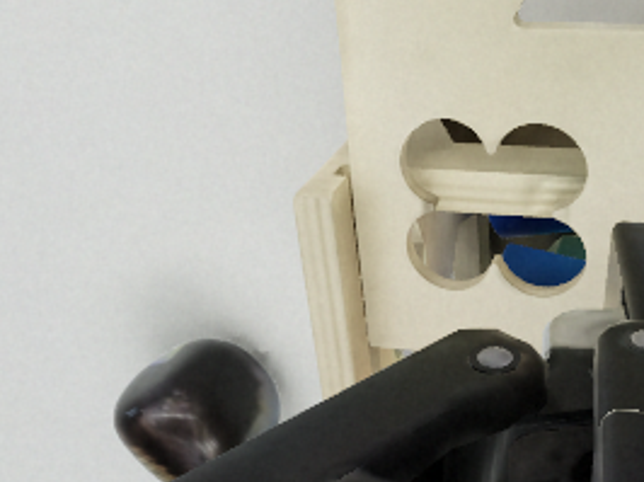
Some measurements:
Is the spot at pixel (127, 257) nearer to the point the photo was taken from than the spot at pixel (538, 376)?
No
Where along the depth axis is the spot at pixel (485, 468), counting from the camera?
Its depth is about 118 millimeters.
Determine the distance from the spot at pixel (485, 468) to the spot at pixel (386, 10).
It's about 113 millimeters.
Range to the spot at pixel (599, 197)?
Around 207 millimeters.
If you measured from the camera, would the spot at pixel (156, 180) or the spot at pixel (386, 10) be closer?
The spot at pixel (386, 10) is nearer the lens.
